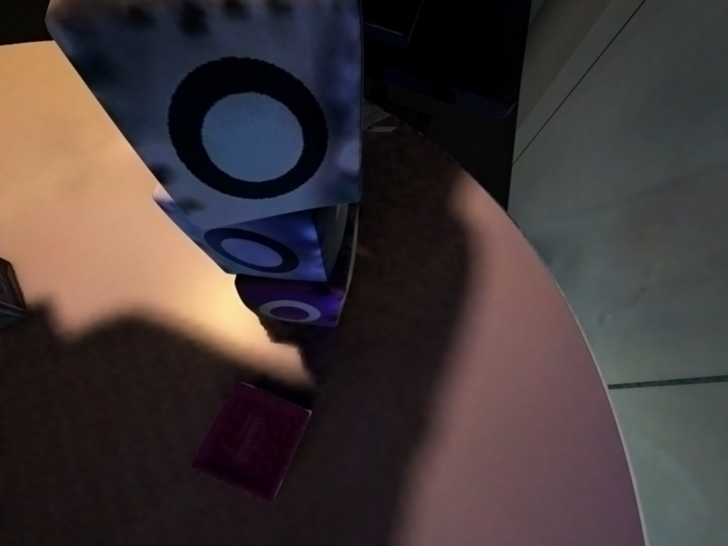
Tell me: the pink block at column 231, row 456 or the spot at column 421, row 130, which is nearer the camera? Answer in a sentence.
The closer one is the pink block at column 231, row 456.
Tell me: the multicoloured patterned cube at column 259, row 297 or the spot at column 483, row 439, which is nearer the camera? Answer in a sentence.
The closer one is the multicoloured patterned cube at column 259, row 297.
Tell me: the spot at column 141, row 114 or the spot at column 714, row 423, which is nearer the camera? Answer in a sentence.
The closer one is the spot at column 141, row 114.
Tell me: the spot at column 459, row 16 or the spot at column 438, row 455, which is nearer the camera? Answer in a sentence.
The closer one is the spot at column 438, row 455.
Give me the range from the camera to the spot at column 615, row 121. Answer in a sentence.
The camera is 1040mm from the spot at column 615, row 121.
